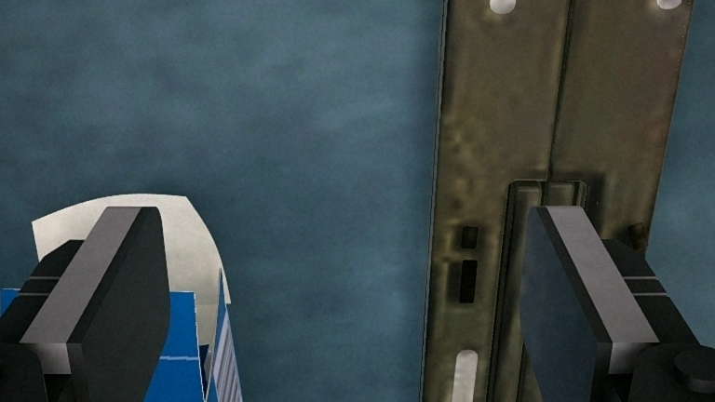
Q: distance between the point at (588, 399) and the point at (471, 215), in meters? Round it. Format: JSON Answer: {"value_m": 0.12}
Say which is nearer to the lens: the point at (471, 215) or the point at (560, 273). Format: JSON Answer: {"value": "point at (560, 273)"}
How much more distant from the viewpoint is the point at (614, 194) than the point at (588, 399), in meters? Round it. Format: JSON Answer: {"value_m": 0.12}
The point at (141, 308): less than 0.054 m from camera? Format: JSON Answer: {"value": false}
